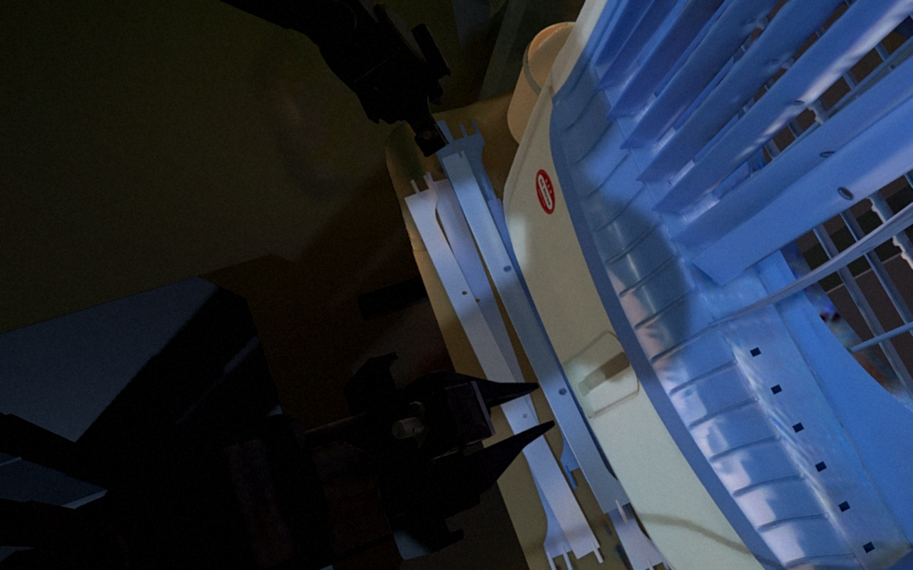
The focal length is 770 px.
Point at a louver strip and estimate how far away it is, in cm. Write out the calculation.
Pixel: (565, 415)
Endpoints: (449, 156), (616, 508)
Size in the image = √((616 - 449)² + (508 - 156)²) = 390 px
Actual size ≈ 46.1 cm
Distance from the camera = focal length · actual size / size in the image = 770 · 46.1 / 390 = 91.0 cm
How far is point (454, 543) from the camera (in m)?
0.376
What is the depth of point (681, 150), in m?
0.543
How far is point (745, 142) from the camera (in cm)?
47.7
